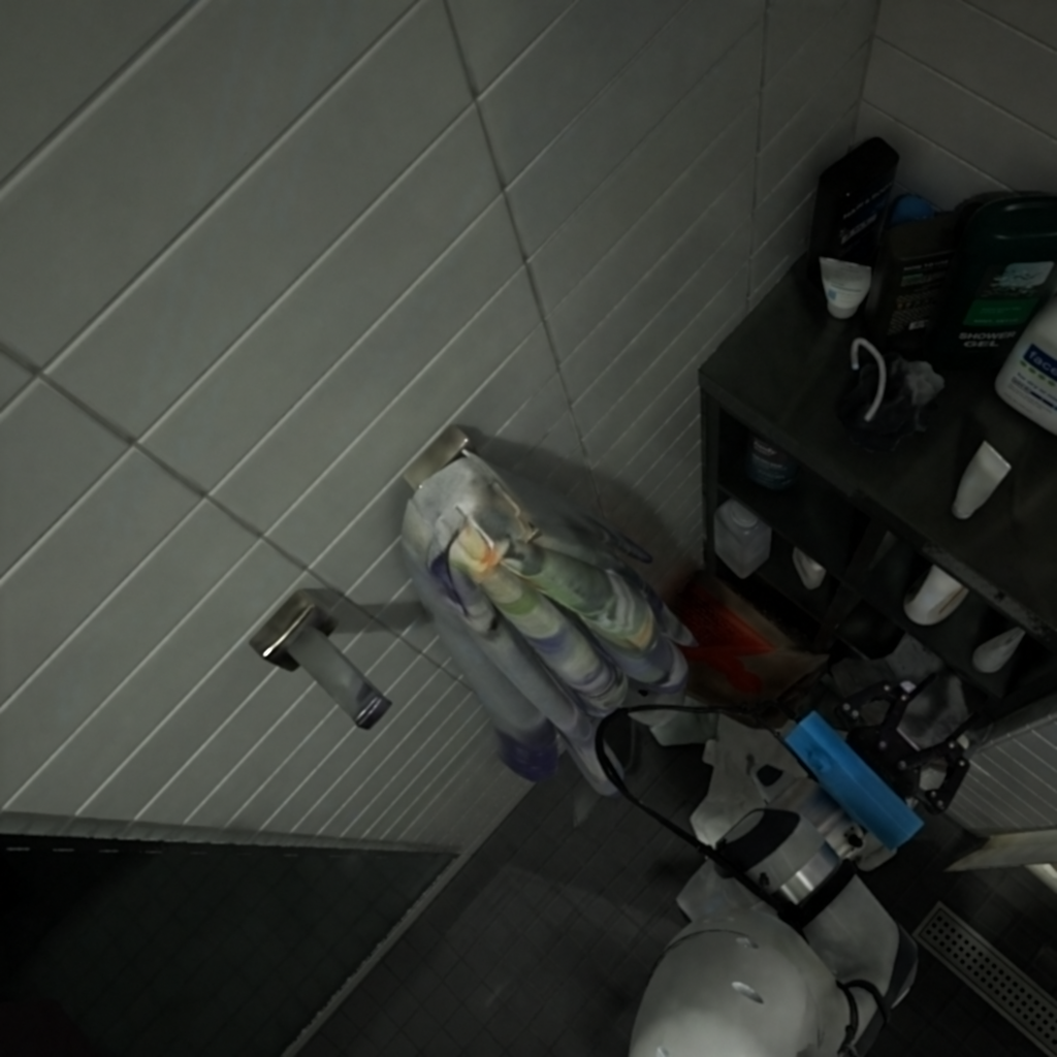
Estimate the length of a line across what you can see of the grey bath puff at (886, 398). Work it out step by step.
Actual size ≈ 8.6 cm
Edges: (867, 450), (902, 357)
Size in pixels = √((902 − 867)² + (450 − 357)²) = 99 px
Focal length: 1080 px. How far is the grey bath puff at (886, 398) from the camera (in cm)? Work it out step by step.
Depth = focal length × actual size ÷ size in pixels = 1080 × 8.6 ÷ 99 = 93.8 cm
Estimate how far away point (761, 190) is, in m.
0.875
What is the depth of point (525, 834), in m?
1.865
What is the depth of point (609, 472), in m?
1.053
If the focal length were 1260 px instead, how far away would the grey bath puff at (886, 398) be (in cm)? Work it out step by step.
Depth = focal length × actual size ÷ size in pixels = 1260 × 8.6 ÷ 99 = 109.5 cm
